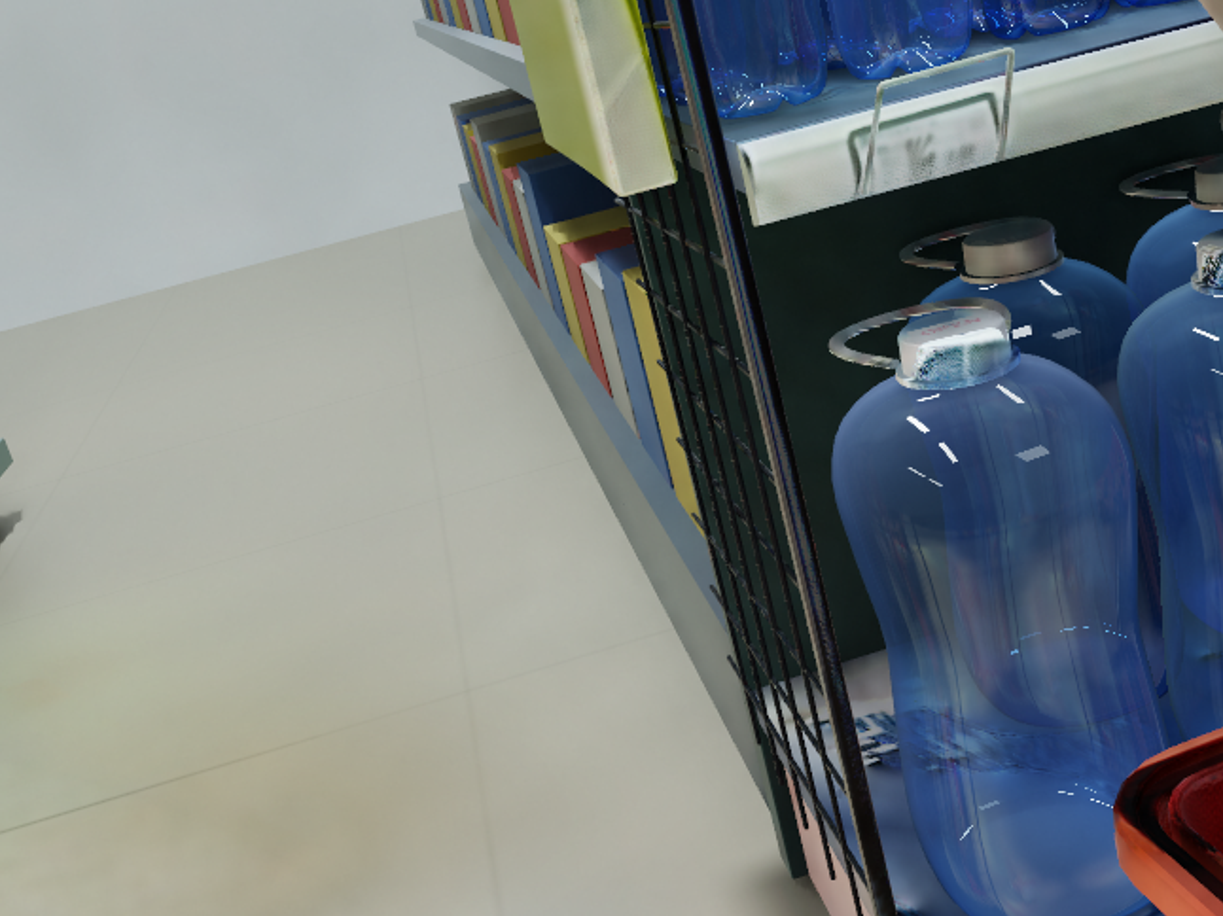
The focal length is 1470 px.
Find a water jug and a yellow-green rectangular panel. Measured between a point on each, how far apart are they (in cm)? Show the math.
Water jug: at (1027, 752), depth ≈ 65.3 cm
Yellow-green rectangular panel: at (578, 55), depth ≈ 59.5 cm
Difference across the image ≈ 35.3 cm
Depth difference = 65.3 − 59.5 = 5.8 cm
Distance = √(difference across the image² + depth difference²) = √(35.3² + 5.8²) = 35.8 cm
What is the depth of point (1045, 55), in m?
0.623
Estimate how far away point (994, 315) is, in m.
0.662
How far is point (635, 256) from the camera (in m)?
1.348
